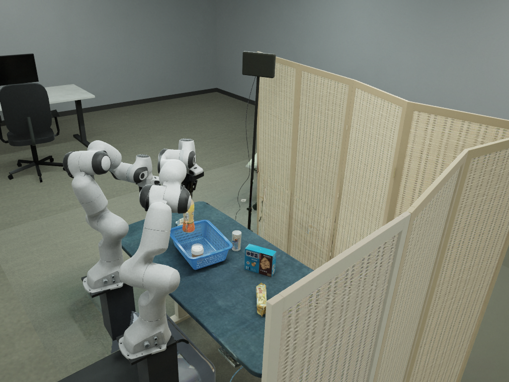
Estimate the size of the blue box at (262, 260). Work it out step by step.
Real size ~ 17.2 cm
Opposite edges: (244, 255), (275, 264)
Size in pixels = sqrt((275 - 244)**2 + (264 - 255)**2) = 32 px
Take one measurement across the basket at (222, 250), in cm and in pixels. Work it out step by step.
Real size ~ 26.3 cm
Opposite edges: (183, 256), (217, 228)
Size in pixels = sqrt((217 - 183)**2 + (256 - 228)**2) = 44 px
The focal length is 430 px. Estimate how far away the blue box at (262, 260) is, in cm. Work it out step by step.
Depth = focal length * real size / size in pixels = 430 * 17.2 / 32 = 231.1 cm
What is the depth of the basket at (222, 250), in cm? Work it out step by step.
Depth = focal length * real size / size in pixels = 430 * 26.3 / 44 = 257.0 cm
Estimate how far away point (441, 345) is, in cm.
205.5
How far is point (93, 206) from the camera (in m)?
1.974
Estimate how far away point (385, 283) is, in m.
1.141
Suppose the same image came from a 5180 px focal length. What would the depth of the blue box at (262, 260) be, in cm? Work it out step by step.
Depth = focal length * real size / size in pixels = 5180 * 17.2 / 32 = 2784.2 cm
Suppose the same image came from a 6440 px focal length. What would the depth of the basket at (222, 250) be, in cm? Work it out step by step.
Depth = focal length * real size / size in pixels = 6440 * 26.3 / 44 = 3849.4 cm
